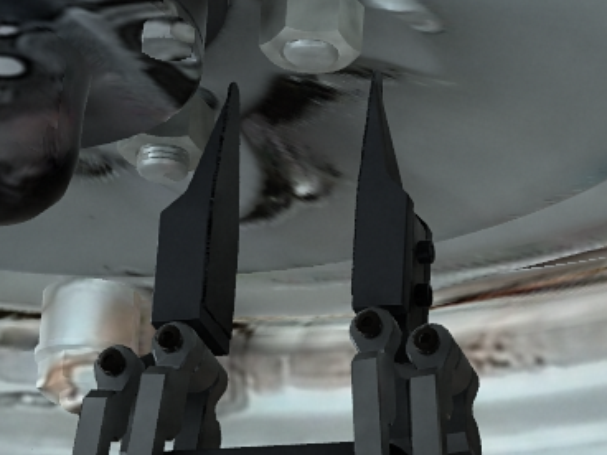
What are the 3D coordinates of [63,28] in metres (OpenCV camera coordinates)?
(-0.051, -0.043, 0.724)

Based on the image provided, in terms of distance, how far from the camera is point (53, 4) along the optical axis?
71.7 centimetres

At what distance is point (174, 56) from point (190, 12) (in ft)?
0.037

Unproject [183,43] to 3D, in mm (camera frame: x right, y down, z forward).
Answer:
(-25, -39, 717)

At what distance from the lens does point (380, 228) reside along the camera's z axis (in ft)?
2.323

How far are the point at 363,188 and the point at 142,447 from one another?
0.240 ft

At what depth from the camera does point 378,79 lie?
0.735 metres

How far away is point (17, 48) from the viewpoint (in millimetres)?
718

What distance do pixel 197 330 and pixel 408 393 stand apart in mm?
47

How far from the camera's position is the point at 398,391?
708 mm

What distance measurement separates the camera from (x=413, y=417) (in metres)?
0.678

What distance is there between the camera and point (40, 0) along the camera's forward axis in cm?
71.7

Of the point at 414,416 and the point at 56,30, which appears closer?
the point at 414,416

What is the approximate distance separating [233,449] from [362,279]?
1.77 inches

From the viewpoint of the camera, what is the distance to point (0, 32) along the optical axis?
0.718 meters

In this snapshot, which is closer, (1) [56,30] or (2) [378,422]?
(2) [378,422]
